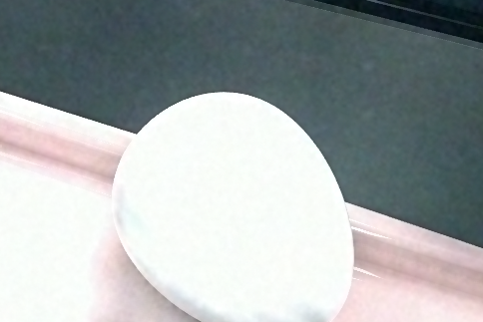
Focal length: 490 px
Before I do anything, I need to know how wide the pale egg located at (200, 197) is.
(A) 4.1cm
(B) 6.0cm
(A)
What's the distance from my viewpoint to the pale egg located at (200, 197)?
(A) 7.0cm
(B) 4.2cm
(A)
